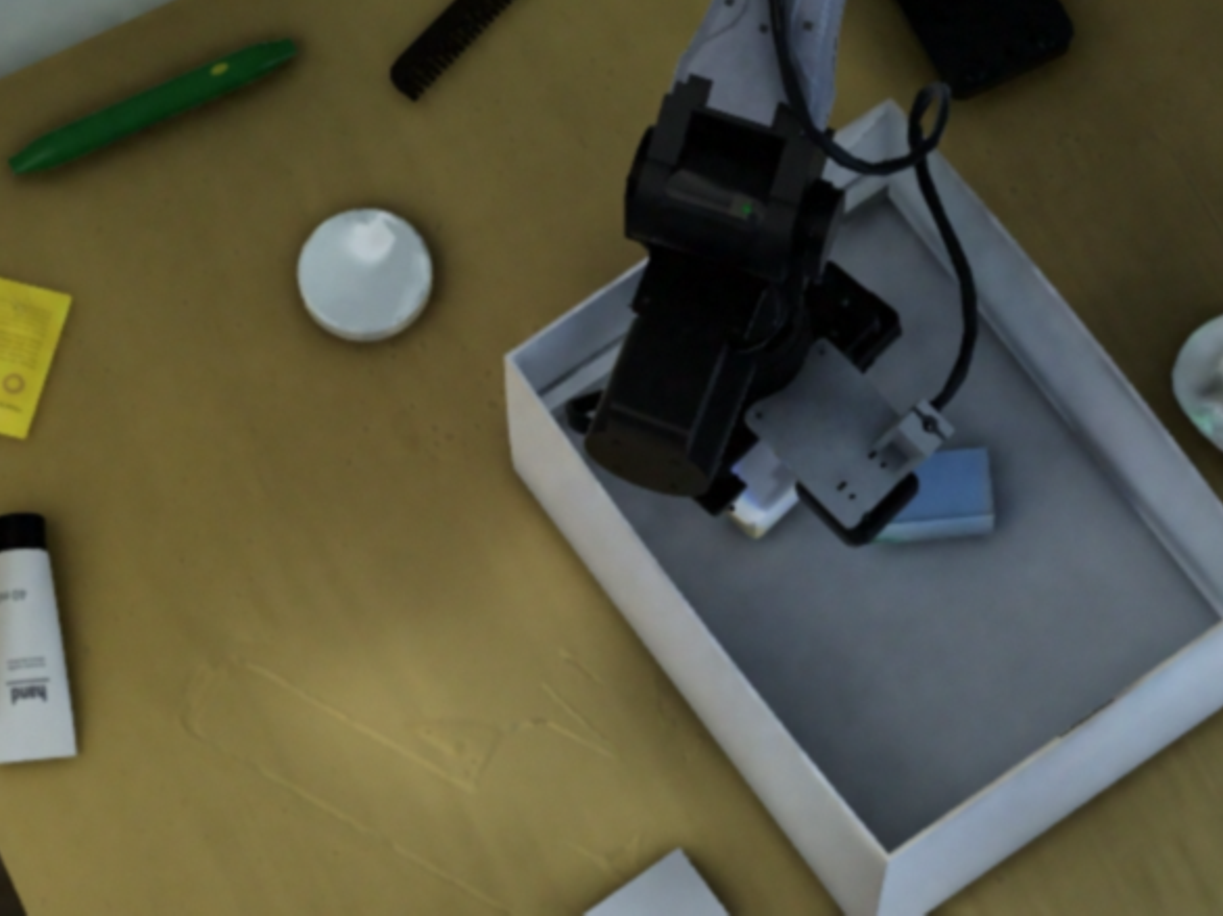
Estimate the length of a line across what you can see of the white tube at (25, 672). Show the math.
True span ≈ 11.6 cm
Opposite edges: (11, 513), (34, 759)
Span in the image = √((34 − 11)² + (759 − 513)²) = 247 px
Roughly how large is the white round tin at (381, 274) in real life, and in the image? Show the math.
True span ≈ 6.4 cm
Opposite edges: (298, 274), (432, 274)
Span in the image = 432 − 298 = 134 px
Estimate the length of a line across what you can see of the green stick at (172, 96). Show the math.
True span ≈ 15.0 cm
Opposite edges: (10, 167), (293, 44)
Span in the image = √((293 − 10)² + (167 − 44)²) = 309 px
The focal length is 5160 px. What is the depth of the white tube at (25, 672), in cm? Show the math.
Distance from the camera = focal length × true span ÷ span in the image = 5160 × 11.6 ÷ 247 = 242.3 cm
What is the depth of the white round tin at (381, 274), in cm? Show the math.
Distance from the camera = focal length × true span ÷ span in the image = 5160 × 6.4 ÷ 134 = 246.4 cm
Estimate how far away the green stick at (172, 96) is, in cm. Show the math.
Distance from the camera = focal length × true span ÷ span in the image = 5160 × 15.0 ÷ 309 = 250.5 cm
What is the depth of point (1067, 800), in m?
2.345
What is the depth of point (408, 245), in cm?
246.9
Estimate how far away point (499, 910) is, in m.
2.369
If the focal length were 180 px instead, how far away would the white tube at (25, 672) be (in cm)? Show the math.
Distance from the camera = focal length × true span ÷ span in the image = 180 × 11.6 ÷ 247 = 8.5 cm
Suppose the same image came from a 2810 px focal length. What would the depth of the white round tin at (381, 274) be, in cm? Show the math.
Distance from the camera = focal length × true span ÷ span in the image = 2810 × 6.4 ÷ 134 = 134.2 cm
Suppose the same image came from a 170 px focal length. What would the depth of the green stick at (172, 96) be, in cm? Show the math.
Distance from the camera = focal length × true span ÷ span in the image = 170 × 15.0 ÷ 309 = 8.3 cm
